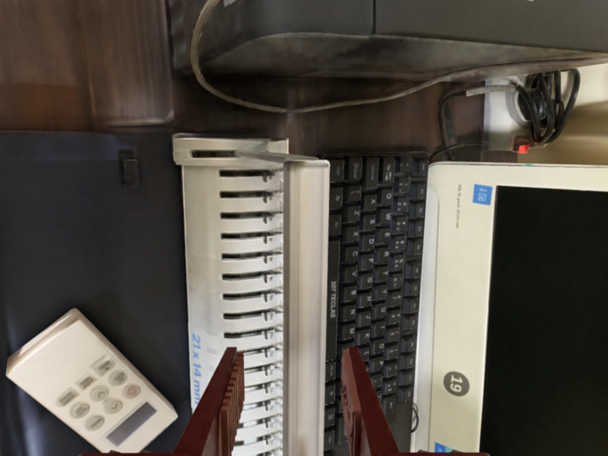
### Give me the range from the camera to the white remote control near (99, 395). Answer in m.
About 0.314 m

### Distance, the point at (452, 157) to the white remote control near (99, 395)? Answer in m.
About 0.395 m

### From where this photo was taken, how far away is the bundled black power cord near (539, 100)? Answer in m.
About 0.469 m

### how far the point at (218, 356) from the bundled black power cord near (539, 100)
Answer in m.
About 0.395 m

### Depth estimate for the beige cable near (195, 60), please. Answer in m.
About 0.272 m

